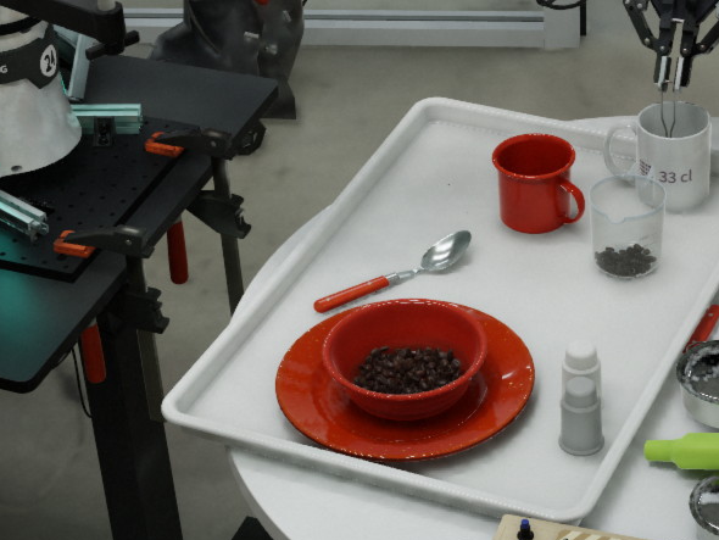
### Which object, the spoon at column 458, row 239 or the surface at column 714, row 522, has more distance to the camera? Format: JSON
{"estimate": "spoon at column 458, row 239"}

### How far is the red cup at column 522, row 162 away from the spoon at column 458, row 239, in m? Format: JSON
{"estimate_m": 0.13}

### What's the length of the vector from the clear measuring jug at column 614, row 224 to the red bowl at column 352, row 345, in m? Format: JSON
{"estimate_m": 0.31}

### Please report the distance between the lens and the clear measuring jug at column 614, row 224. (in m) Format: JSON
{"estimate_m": 2.23}

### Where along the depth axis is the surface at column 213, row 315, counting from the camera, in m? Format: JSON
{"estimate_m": 3.52}

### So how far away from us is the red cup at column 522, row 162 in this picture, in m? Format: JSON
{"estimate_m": 2.39}

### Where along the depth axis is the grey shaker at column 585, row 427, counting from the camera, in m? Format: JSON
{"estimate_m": 2.03}

